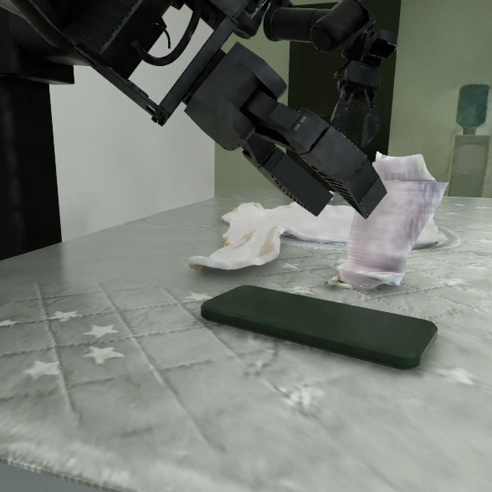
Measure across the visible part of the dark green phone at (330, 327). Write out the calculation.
Physical span ≈ 15.7 cm
Endpoints: (203, 302), (430, 348)
Span in the image = √((430 - 203)² + (348 - 302)²) = 232 px
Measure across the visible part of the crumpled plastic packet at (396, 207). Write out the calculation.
Physical span ≈ 13.2 cm
Endpoints: (364, 290), (418, 153)
Span in the image = √((418 - 364)² + (290 - 153)²) = 147 px
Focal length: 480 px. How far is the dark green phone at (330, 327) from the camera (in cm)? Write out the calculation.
Distance = focal length · physical span / span in the image = 480 · 15.7 / 232 = 32.5 cm
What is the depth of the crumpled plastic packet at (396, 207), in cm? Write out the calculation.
Distance = focal length · physical span / span in the image = 480 · 13.2 / 147 = 43.1 cm
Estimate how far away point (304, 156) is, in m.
0.356
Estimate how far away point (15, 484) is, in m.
0.208
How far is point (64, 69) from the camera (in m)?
1.043
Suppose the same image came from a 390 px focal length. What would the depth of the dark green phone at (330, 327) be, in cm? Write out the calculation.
Distance = focal length · physical span / span in the image = 390 · 15.7 / 232 = 26.4 cm
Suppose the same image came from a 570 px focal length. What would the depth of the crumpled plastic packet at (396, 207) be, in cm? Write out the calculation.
Distance = focal length · physical span / span in the image = 570 · 13.2 / 147 = 51.2 cm
